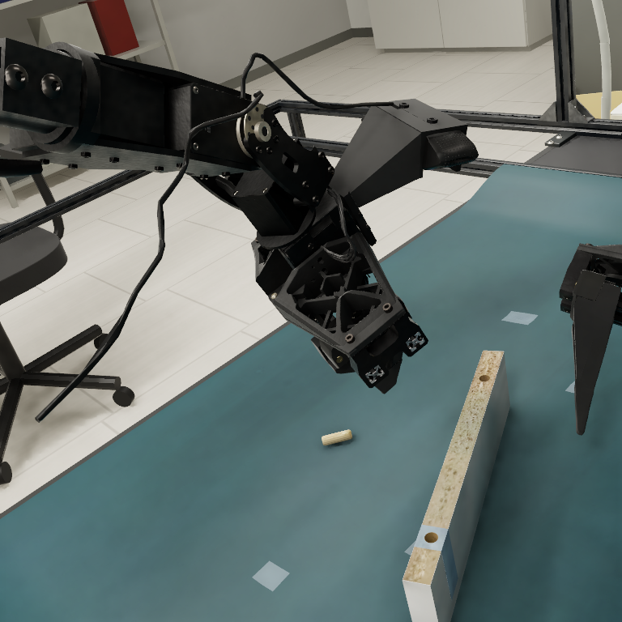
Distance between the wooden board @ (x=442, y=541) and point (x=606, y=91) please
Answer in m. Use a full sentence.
The distance separating the wooden board @ (x=442, y=541) and point (x=606, y=91) is roughly 0.859 m.

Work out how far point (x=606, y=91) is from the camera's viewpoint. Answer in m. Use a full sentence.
Point (x=606, y=91) has a depth from the camera of 1.068 m.

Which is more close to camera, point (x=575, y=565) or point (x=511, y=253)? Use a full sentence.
Point (x=575, y=565) and point (x=511, y=253) differ in depth, and the closer of them is point (x=575, y=565).

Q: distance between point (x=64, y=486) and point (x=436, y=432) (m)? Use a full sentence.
The distance separating point (x=64, y=486) and point (x=436, y=432) is roughly 0.322 m.

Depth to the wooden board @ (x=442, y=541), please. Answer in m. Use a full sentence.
From where the picture was taken, the wooden board @ (x=442, y=541) is about 0.426 m away.

